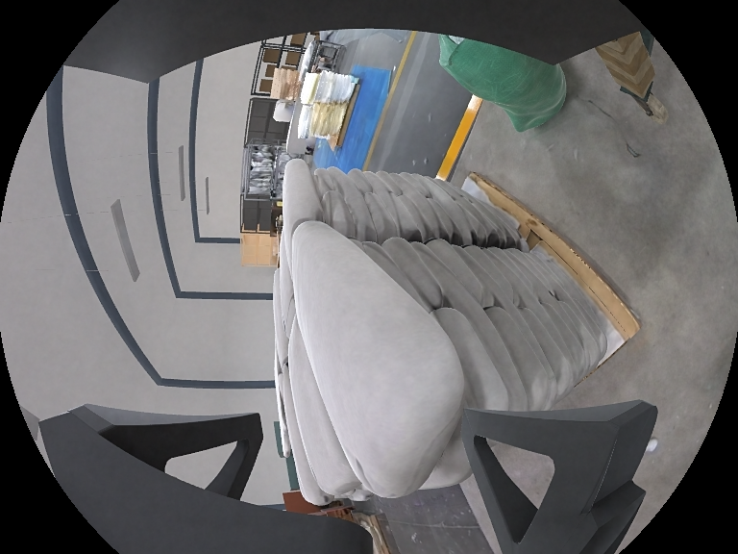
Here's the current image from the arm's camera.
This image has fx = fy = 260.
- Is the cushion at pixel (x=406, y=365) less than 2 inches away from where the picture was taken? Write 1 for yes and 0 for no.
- 0
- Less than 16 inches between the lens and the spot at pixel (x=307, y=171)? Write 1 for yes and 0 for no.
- 0
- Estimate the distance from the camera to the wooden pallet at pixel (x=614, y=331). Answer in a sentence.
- The camera is 19.4 inches from the wooden pallet at pixel (x=614, y=331).
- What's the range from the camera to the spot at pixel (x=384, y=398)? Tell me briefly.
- Around 5.6 inches.
